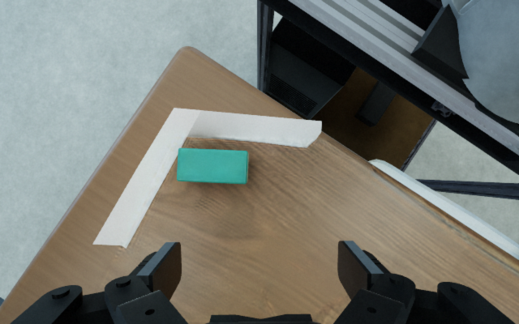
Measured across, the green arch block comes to 3 centimetres.
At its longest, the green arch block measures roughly 6 centimetres.
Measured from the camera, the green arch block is 22 centimetres away.
